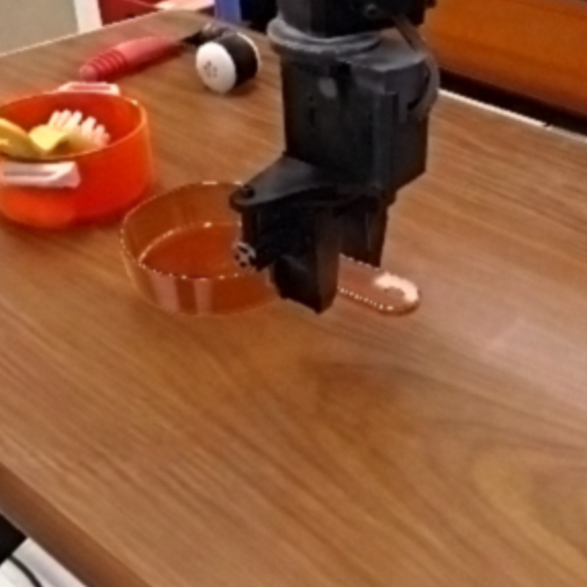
(1) Farther one, the point at (500, 230) or the red handled fork at (131, 54)?
Solution: red handled fork at (131, 54)
(2) Is it the case that the point at (489, 287) lies farther from the camera than the yellow brush at (58, 144)? True or false?
Solution: false
(3) farther from camera: the point at (342, 324) or the point at (442, 569)?
Solution: point at (342, 324)
(4) From the camera, how far is the point at (142, 514)? Give it in mm. Just the number.
Solution: 295
(5) distance camera the point at (551, 545)
Give it in mm. Just the number.
Solution: 269
(6) how far away is the point at (538, 543) from the camera in this shot
Give it in mm. Just the number.
Solution: 271
(7) Distance, the yellow brush at (58, 144) to the red handled fork at (131, 54)? Give it in mm. Just the number.
Solution: 188
